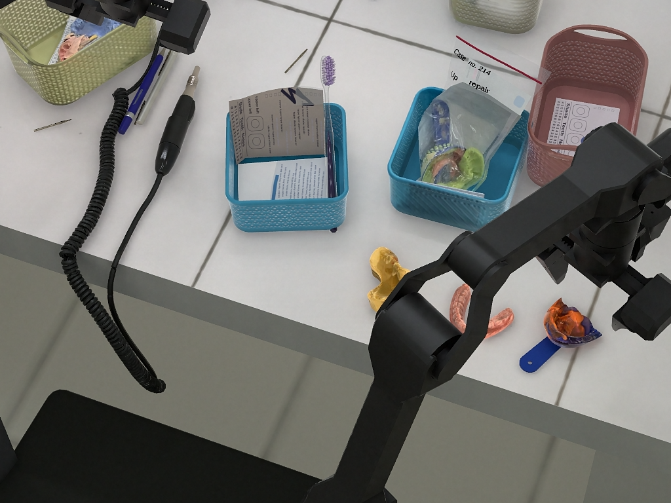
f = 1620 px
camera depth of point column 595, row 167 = 5 feet
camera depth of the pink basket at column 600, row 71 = 7 feet
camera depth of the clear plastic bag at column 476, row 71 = 6 feet
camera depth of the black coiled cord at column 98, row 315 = 6 feet
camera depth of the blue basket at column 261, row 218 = 6 feet
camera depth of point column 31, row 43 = 7 feet
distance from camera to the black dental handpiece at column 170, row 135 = 7 feet
